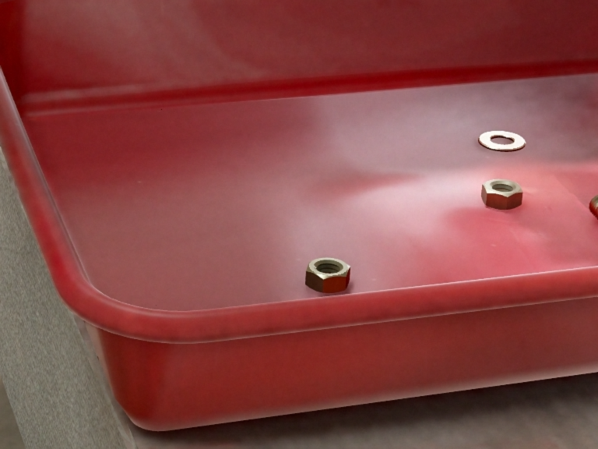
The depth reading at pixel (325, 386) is 42.6 cm.
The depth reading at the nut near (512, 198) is 54.5 cm.
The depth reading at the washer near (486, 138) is 59.6 cm.
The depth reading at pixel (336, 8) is 63.3 cm.
